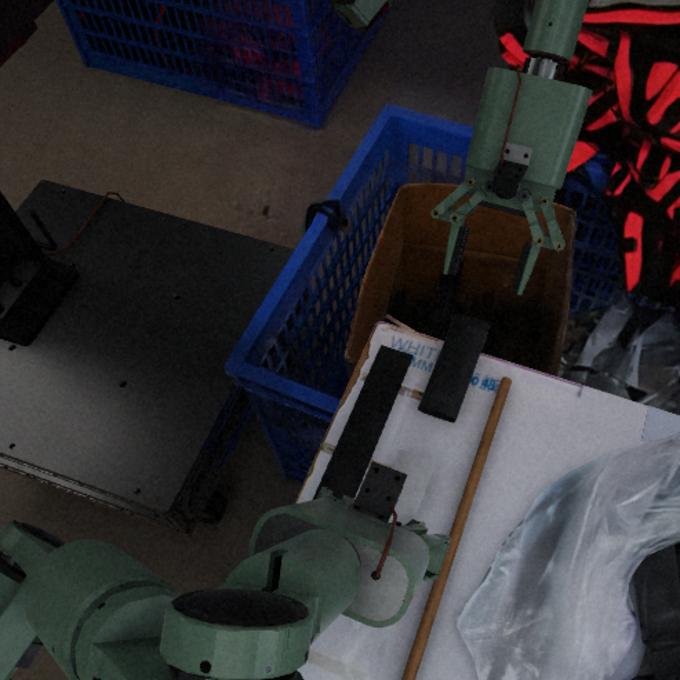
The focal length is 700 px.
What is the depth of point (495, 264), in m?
1.42
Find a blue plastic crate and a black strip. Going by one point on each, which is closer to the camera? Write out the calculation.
Blue plastic crate: at (425, 133), depth ≈ 132.6 cm
Black strip: at (366, 439), depth ≈ 68.8 cm
Comparison: 68.8 < 132.6
Answer: black strip
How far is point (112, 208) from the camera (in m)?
1.37
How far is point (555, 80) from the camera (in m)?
0.64
